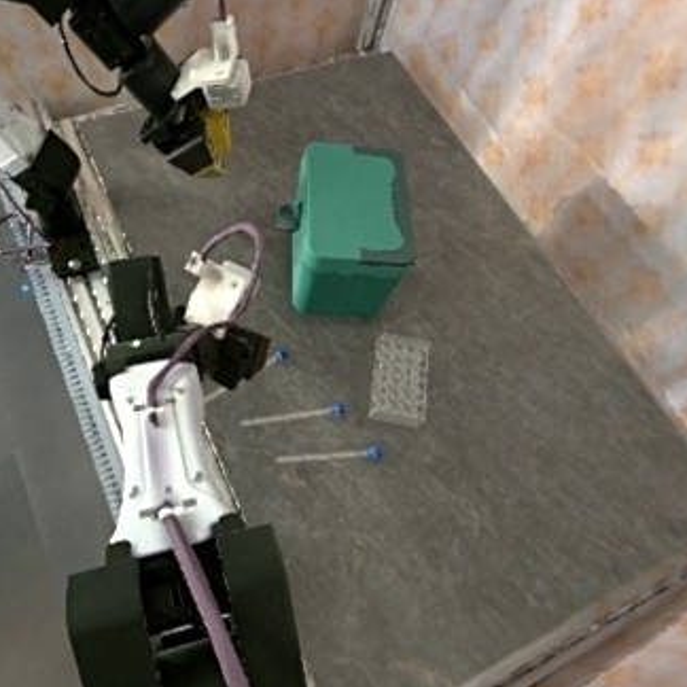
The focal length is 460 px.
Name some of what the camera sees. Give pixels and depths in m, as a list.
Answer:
- green box (348,234): 0.665 m
- clear test tube rack (397,384): 0.742 m

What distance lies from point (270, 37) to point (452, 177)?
48.3cm

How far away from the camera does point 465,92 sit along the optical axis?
1019 millimetres

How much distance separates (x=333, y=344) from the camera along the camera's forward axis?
2.471 ft

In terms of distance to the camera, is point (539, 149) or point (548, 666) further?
point (539, 149)

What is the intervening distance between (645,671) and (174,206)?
956mm

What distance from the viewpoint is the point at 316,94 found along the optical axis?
1024 mm

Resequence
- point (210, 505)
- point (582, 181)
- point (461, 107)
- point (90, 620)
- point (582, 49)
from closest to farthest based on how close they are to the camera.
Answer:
point (90, 620), point (210, 505), point (582, 49), point (582, 181), point (461, 107)

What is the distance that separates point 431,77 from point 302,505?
3.005ft

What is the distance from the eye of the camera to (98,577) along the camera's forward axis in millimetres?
163

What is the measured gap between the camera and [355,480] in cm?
65.4

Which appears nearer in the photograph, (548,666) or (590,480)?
(548,666)

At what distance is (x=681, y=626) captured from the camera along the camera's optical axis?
0.670 m

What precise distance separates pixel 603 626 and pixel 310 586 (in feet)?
1.478

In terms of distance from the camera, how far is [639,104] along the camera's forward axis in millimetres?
786

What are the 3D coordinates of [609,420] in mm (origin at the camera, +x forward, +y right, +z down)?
(816, 402, 146)

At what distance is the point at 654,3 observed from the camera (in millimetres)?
740

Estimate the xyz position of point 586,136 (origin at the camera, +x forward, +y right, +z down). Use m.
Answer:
(0.856, 0.350, -0.299)
